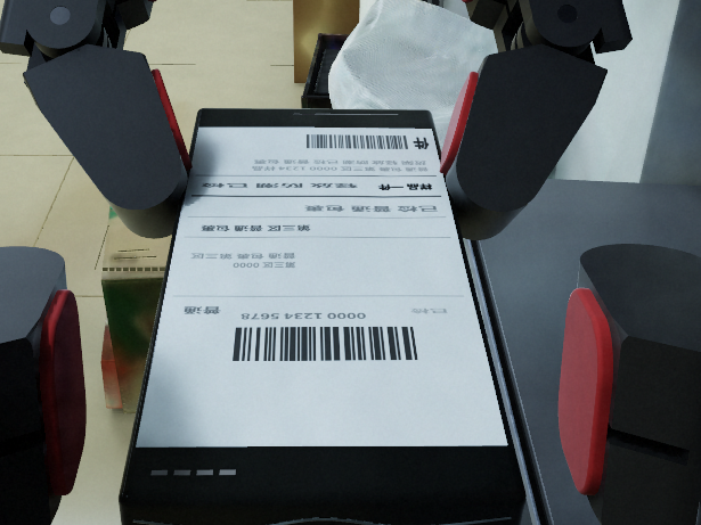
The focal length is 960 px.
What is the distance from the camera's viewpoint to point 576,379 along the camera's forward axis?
0.181 meters

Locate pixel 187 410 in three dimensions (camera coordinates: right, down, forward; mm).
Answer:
(-36, 32, 207)

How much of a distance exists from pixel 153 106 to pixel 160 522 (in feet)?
0.426

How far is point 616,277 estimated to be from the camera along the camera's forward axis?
0.183m

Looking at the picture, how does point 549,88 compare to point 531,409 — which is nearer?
point 549,88

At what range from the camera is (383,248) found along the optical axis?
263mm

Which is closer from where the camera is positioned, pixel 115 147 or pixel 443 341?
pixel 443 341

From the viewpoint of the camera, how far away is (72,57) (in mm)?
276

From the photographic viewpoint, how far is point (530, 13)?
28.7cm

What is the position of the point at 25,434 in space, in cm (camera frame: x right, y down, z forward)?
(-5.7, 3.0, 16.4)

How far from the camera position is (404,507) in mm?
193

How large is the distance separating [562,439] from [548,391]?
57.6 centimetres

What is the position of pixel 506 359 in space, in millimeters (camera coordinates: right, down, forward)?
(127, 79, 792)

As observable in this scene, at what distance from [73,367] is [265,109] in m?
0.169

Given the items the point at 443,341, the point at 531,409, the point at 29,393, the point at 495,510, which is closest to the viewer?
the point at 29,393

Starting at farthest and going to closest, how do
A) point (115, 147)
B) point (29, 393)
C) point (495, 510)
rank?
point (115, 147) → point (495, 510) → point (29, 393)

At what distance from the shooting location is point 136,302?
146.2 cm

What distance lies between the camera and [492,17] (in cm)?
32.0

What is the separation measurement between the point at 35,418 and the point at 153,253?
1347mm

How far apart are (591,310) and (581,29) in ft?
0.459

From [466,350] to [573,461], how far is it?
5.2 centimetres

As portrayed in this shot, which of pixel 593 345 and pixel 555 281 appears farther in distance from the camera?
pixel 555 281

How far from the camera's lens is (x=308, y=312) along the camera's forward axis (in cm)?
23.8
